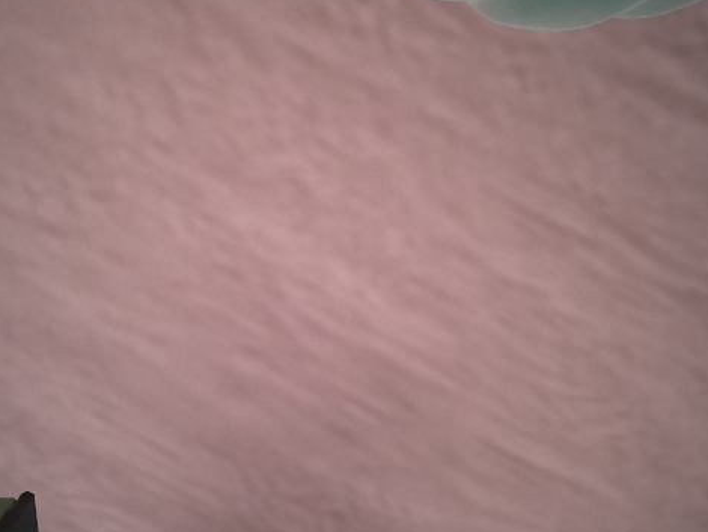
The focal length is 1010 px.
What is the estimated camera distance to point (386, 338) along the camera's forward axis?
24.9 centimetres

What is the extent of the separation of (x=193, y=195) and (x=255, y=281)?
2.6cm

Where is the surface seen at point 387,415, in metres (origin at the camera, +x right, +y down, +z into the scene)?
(0.009, 0.038, 0.257)

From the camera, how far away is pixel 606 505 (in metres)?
0.269

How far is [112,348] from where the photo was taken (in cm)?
24.7

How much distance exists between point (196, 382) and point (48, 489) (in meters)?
0.051

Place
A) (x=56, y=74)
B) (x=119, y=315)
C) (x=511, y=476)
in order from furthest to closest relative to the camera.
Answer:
(x=511, y=476), (x=119, y=315), (x=56, y=74)

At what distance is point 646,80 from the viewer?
0.751ft

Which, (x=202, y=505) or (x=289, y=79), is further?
(x=202, y=505)

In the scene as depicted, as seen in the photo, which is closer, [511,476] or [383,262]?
[383,262]

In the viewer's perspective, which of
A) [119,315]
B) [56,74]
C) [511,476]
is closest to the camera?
[56,74]

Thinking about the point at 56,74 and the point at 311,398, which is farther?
the point at 311,398

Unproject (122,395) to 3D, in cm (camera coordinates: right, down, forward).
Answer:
(-5.8, 3.3, 25.2)

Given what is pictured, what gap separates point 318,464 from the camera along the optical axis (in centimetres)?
26.1

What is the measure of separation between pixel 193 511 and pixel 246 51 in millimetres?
121

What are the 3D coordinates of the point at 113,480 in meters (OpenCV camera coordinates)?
(-0.063, 0.056, 0.261)

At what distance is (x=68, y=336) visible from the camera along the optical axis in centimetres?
24.6

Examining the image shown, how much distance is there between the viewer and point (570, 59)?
0.227 meters

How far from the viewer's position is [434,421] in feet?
0.846

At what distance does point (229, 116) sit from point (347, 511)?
0.109 m

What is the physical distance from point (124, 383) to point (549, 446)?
11.0 cm

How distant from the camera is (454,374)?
253 mm
